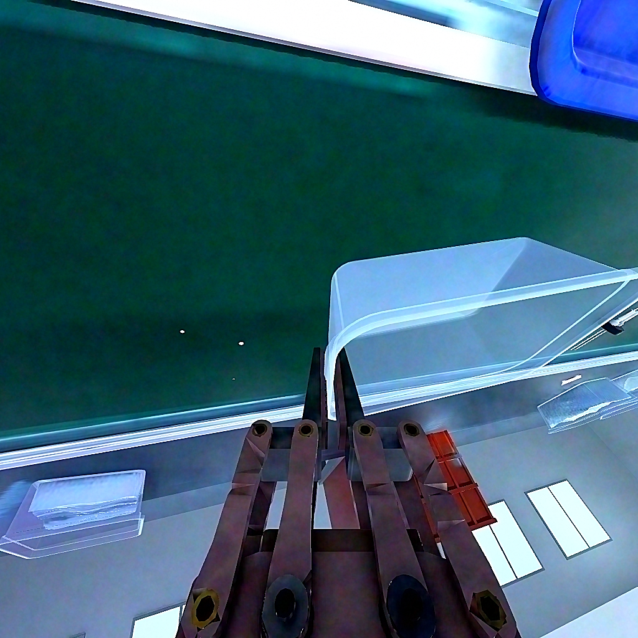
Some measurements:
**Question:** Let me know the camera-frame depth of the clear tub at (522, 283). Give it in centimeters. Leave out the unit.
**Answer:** 13

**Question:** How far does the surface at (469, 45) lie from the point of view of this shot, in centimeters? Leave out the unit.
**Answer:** 10

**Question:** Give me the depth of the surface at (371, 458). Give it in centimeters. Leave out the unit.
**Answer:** 9

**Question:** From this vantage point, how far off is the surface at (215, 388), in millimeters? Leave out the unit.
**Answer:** 265

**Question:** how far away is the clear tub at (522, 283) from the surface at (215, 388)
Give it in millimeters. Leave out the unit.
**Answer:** 272

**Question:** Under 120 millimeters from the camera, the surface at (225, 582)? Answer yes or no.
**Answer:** Yes

